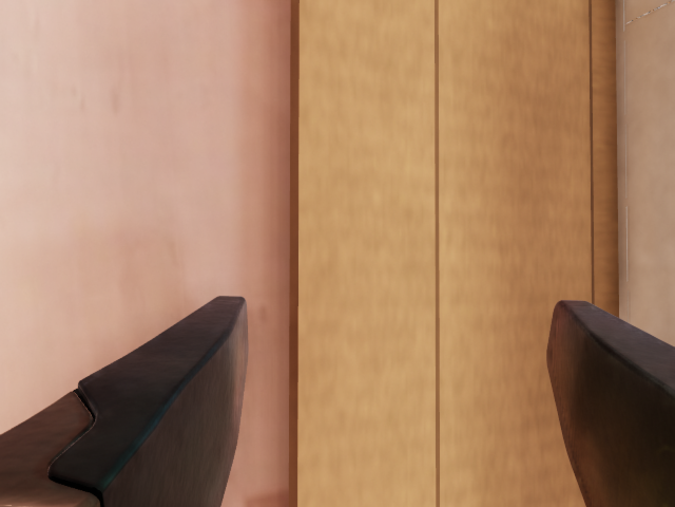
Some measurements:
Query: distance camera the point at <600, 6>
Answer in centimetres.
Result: 16.2 cm
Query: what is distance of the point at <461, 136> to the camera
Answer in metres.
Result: 0.136 m
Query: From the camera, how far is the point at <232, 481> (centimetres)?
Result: 13.9 cm
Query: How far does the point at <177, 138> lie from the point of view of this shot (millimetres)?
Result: 138 mm
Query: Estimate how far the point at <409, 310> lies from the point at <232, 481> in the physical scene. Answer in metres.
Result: 0.047 m
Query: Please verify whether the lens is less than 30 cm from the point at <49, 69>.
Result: Yep
